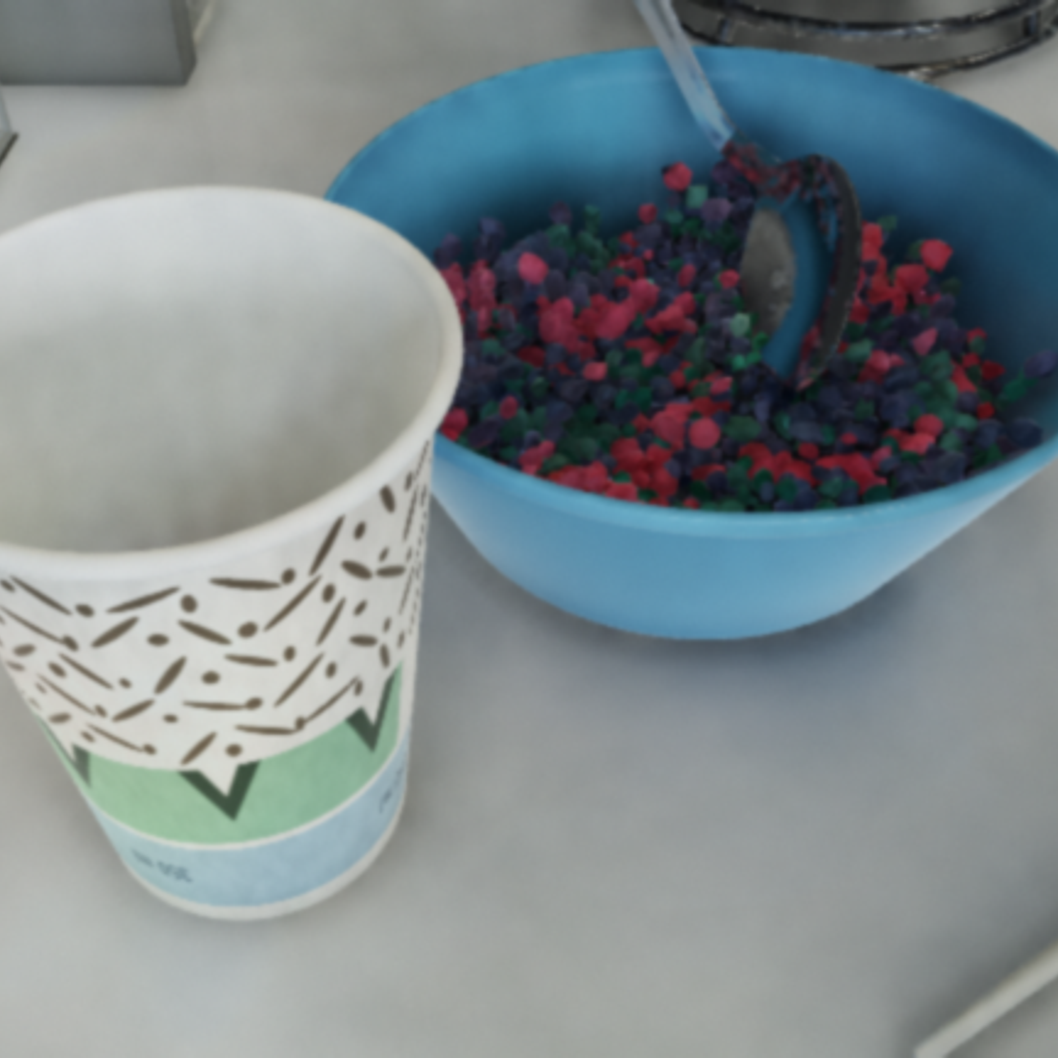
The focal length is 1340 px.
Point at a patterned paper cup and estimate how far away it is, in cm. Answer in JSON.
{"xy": [175, 461], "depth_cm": 25.8}
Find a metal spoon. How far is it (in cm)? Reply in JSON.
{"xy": [797, 255], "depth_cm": 32.5}
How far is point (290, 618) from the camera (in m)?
0.187
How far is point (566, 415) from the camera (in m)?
0.288
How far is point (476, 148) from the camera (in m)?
0.349
